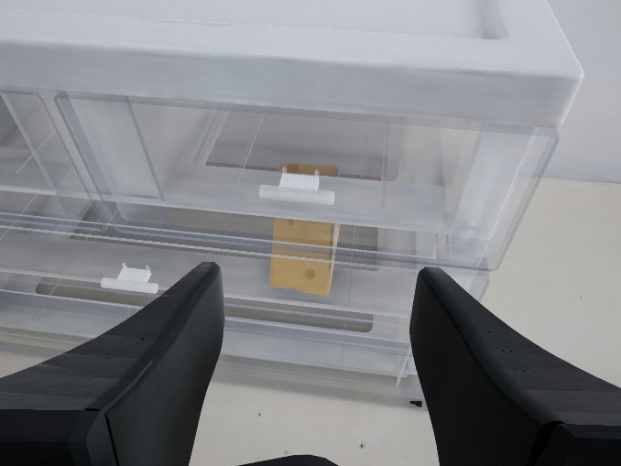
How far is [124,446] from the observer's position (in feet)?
0.208

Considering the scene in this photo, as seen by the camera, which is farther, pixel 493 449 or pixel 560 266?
pixel 560 266

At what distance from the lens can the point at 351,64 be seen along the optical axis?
5.38 inches

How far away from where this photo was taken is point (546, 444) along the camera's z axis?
0.058 m

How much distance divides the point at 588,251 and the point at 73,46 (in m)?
0.405

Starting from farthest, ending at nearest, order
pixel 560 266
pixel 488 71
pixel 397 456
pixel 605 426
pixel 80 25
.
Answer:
pixel 560 266, pixel 397 456, pixel 80 25, pixel 488 71, pixel 605 426

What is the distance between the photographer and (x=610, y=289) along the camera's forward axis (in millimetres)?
364

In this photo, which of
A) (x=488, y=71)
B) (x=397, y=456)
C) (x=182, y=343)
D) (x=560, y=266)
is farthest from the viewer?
(x=560, y=266)

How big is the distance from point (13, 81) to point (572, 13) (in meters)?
0.371

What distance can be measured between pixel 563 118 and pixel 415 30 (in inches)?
2.22

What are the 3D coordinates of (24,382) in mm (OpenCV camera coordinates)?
(-40, 21, 66)

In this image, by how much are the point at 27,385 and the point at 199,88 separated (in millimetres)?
110

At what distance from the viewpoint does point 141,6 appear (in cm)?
17.0

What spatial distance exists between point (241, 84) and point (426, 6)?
0.257 feet

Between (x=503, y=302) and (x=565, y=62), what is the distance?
25.7cm

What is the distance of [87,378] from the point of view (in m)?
0.068

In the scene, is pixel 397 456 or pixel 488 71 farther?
pixel 397 456

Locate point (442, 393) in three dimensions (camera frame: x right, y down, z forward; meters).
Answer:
(0.029, 0.035, 0.100)

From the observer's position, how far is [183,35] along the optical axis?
14.7 centimetres

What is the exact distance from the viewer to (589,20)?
346 mm

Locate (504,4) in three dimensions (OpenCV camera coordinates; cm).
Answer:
(7.0, -8.2, 16.3)

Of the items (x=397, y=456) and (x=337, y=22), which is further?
(x=397, y=456)

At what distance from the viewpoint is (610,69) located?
1.216 feet
